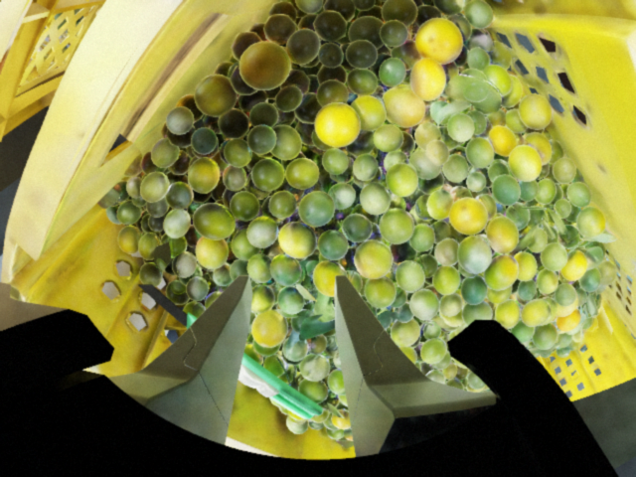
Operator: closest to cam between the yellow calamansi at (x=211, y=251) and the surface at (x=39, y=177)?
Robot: surface at (x=39, y=177)
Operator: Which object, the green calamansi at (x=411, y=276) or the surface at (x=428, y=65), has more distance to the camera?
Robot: green calamansi at (x=411, y=276)
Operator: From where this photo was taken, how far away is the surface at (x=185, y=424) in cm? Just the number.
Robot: 6.7
